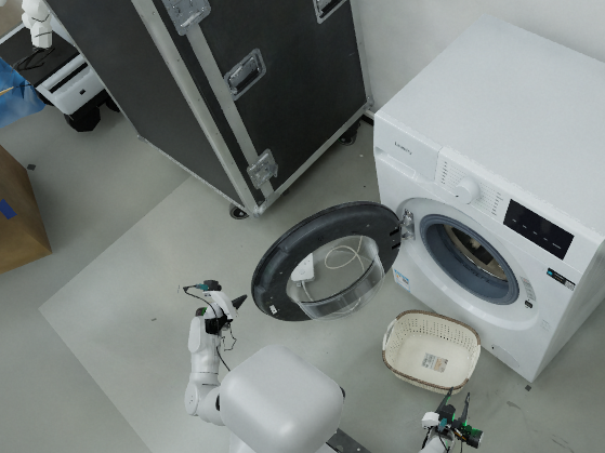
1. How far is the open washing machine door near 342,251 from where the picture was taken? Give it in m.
Measured from the camera, the open washing machine door near 342,251 is 1.44 m away.
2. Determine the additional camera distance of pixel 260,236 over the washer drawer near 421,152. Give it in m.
The depth of pixel 260,236 minus the depth of the washer drawer near 421,152 comes out to 1.01 m.
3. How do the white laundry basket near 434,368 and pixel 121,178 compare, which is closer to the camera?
Measured from the camera, the closer of the white laundry basket near 434,368 and pixel 121,178 is the white laundry basket near 434,368.
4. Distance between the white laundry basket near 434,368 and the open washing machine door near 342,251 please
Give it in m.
The actual distance between the white laundry basket near 434,368 and the open washing machine door near 342,251 is close to 0.65 m.
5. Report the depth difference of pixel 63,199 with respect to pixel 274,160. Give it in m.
From the camera, pixel 63,199 is more distant than pixel 274,160 by 0.60 m.
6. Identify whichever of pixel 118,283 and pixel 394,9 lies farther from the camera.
Between pixel 118,283 and pixel 394,9, the one lying at greater depth is pixel 118,283.
